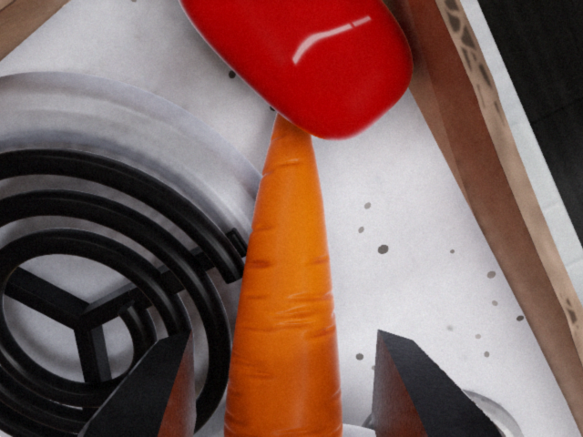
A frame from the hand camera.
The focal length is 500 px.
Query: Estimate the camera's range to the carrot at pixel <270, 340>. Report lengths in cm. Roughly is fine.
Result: 11 cm.
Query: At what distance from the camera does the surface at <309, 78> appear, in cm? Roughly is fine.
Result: 10 cm.
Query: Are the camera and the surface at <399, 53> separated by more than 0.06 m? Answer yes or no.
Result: Yes.
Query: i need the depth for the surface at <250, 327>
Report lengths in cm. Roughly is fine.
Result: 12 cm.
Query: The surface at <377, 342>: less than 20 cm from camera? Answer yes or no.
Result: Yes.
